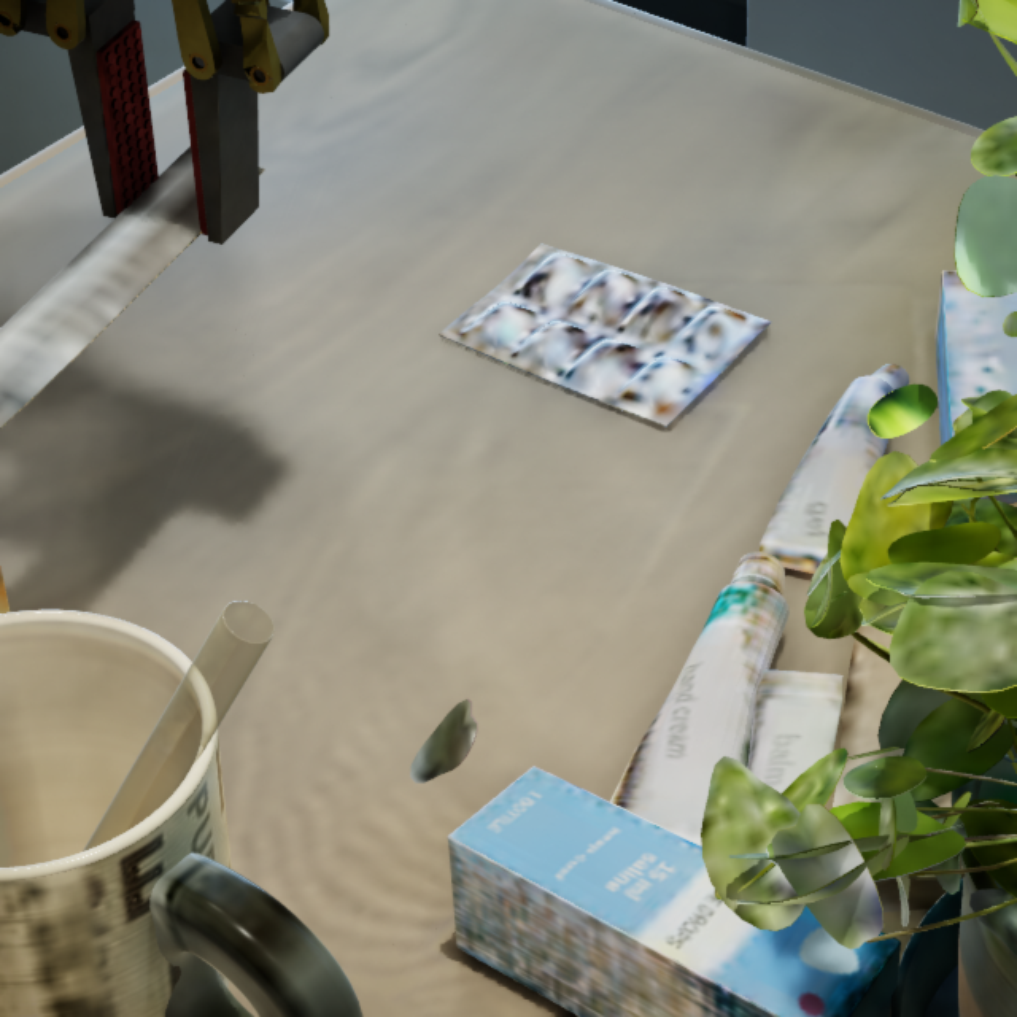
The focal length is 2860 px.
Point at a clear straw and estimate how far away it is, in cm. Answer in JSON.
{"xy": [212, 688], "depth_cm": 63.0}
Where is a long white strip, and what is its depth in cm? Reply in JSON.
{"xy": [61, 318], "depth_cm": 81.2}
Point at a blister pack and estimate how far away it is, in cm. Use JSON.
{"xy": [623, 367], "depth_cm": 98.1}
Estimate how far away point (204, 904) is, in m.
0.634
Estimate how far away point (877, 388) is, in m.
0.945
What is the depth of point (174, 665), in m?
0.679
